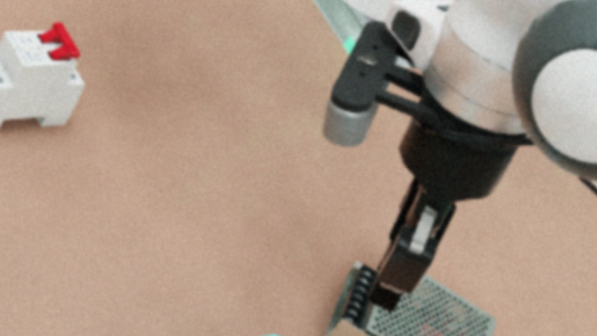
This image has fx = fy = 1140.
The distance of the white circuit breaker at (44,88) from the spot at (356,108) is about 286 mm.
The distance of the spot at (483,289) from the spot at (486,190) is about 323 mm.
The distance of the spot at (341,176) from the spot at (74,106) is about 272 mm.
